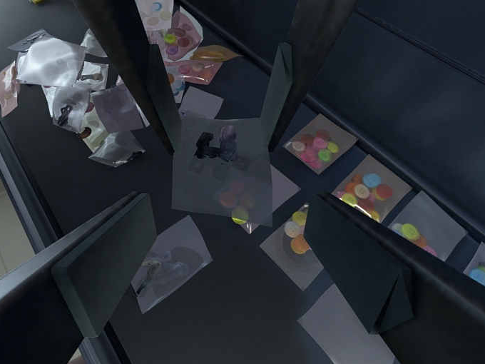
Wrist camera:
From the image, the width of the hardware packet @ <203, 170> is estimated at 5.1 cm.
